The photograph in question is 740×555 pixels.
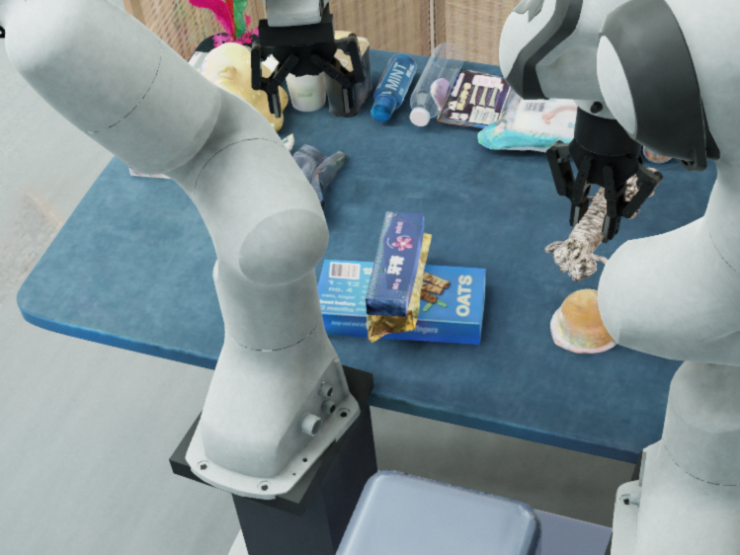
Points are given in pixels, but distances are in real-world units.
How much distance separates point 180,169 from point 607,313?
17.35 inches

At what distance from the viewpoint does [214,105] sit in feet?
3.628

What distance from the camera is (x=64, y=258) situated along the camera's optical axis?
5.530 ft

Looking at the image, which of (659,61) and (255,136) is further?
(255,136)

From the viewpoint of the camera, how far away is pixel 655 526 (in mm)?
1181

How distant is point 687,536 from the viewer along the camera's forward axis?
1.163 metres

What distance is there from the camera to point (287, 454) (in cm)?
135.3

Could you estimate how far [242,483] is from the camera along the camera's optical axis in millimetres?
1349

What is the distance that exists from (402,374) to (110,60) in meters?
0.621

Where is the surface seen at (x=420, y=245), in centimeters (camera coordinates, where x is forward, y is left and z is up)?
(152.6, -6.4, 4.1)

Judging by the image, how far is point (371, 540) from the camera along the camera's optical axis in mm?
1281

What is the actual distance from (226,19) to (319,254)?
926mm

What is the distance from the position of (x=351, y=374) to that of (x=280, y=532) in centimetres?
25.4

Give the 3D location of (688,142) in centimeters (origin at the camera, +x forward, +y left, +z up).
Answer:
(76.5, -20.2, 8.6)

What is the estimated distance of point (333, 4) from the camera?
2503 mm

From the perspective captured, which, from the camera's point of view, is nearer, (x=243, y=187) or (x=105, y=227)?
(x=243, y=187)

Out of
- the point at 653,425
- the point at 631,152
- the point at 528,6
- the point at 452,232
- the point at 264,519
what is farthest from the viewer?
the point at 452,232
